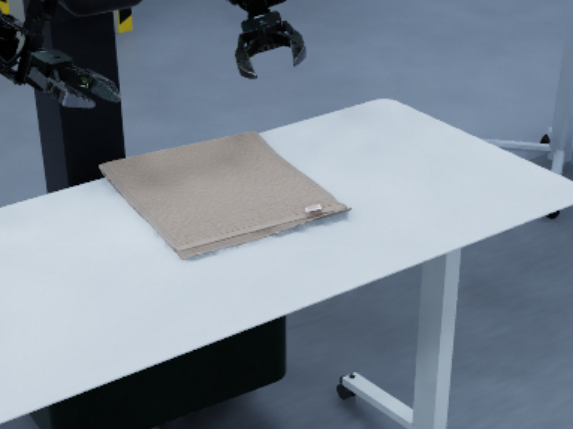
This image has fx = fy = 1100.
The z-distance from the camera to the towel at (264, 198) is 6.6 ft.
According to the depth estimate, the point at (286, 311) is 5.5 ft from the camera.
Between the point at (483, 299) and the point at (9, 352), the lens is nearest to the point at (9, 352).
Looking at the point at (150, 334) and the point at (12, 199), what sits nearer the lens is the point at (150, 334).
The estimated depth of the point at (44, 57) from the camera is 6.5 ft.
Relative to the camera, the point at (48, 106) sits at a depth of 8.3 ft.
